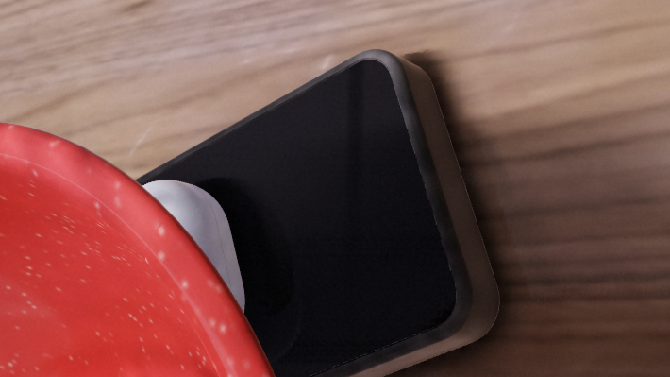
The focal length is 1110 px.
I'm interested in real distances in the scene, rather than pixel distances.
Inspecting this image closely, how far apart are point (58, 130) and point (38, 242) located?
0.194 meters

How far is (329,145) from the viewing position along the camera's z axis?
295mm

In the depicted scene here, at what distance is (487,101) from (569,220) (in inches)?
1.55

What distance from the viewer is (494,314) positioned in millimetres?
278

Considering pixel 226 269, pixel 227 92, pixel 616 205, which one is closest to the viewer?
pixel 616 205

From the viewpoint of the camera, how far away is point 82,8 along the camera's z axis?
387 mm

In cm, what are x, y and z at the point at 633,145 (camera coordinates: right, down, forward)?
(7.1, -1.0, 26.9)

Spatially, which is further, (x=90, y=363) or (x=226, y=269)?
(x=226, y=269)

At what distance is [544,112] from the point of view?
0.928 feet

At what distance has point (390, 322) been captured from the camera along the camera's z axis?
27.6 cm

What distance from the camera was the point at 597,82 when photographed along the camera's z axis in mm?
276

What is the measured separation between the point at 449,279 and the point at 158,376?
0.280ft

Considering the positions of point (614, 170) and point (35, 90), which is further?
point (35, 90)

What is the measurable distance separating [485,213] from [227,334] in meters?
0.158

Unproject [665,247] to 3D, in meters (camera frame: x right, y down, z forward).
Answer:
(0.076, 0.013, 0.261)

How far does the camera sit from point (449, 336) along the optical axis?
0.268m

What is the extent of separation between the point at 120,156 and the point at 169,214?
0.222 meters

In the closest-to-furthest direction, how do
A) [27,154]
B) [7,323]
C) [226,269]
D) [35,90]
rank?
1. [27,154]
2. [7,323]
3. [226,269]
4. [35,90]

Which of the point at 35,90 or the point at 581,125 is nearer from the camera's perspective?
the point at 581,125

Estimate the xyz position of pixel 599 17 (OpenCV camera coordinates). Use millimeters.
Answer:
(65, -42, 279)

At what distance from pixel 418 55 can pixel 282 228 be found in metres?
0.060

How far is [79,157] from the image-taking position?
0.159 m

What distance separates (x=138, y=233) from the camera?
150 mm
